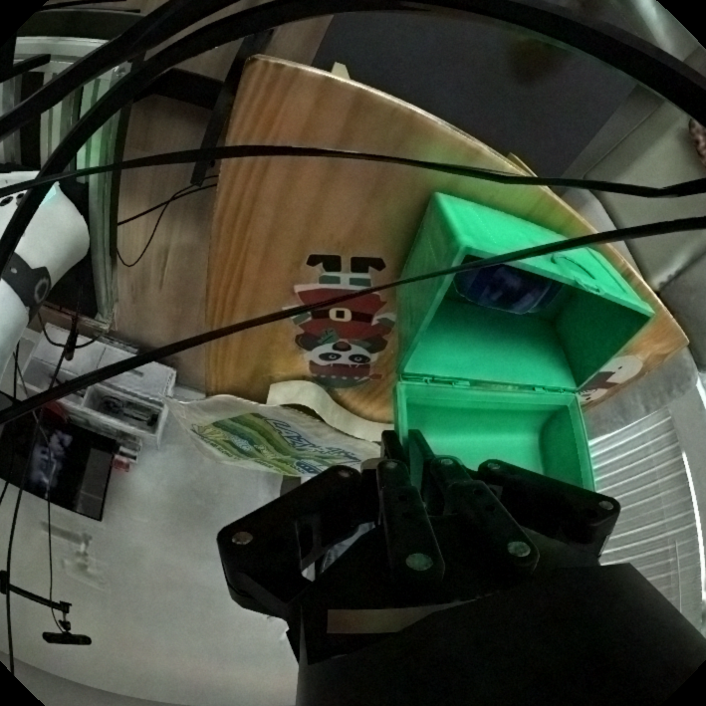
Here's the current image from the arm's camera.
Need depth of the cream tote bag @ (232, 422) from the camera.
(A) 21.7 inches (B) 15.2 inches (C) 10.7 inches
(B)

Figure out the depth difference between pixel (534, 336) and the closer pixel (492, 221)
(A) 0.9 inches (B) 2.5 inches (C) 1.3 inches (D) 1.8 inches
(B)

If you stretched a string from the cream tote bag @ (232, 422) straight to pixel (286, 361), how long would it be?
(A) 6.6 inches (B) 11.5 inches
(A)

